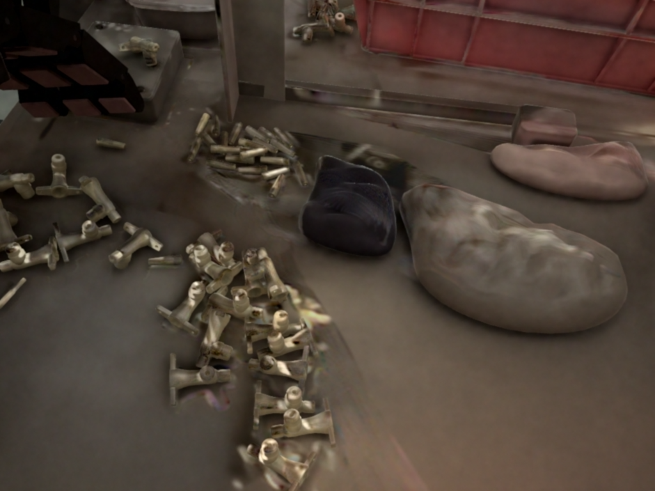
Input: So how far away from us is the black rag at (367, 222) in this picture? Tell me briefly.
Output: Roughly 46.6cm.
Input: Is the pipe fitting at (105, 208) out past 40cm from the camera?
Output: Yes
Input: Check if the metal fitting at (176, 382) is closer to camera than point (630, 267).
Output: Yes
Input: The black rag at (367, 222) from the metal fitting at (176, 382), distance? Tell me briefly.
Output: Roughly 18.9cm in a straight line.
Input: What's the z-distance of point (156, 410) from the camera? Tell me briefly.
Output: Looks like 40.0cm.
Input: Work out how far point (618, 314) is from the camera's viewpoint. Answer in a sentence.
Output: The camera is 46.1cm from point (618, 314).
